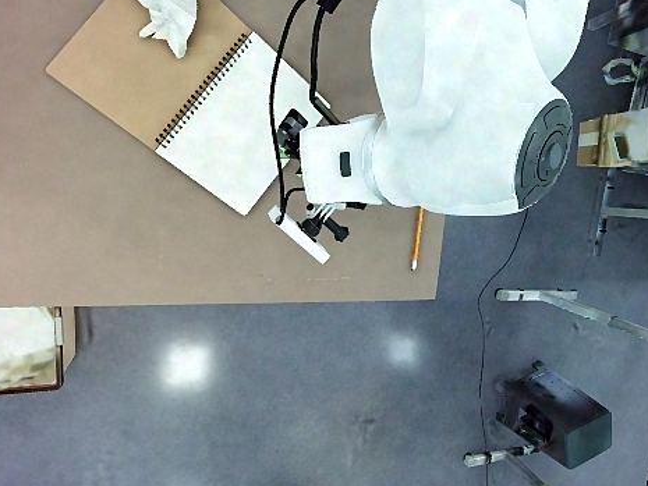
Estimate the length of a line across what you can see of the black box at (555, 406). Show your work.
Physical span ≈ 37.3 cm
Edges: (529, 444), (572, 384)
Span in the image = √((572 - 529)² + (444 - 384)²) = 74 px
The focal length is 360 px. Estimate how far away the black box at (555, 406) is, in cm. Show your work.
Distance = focal length · physical span / span in the image = 360 · 37.3 / 74 = 181.5 cm
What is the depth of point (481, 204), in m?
0.245
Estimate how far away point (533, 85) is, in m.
0.214
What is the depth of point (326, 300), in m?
0.598
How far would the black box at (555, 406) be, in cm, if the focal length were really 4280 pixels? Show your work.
Distance = focal length · physical span / span in the image = 4280 · 37.3 / 74 = 2157.4 cm
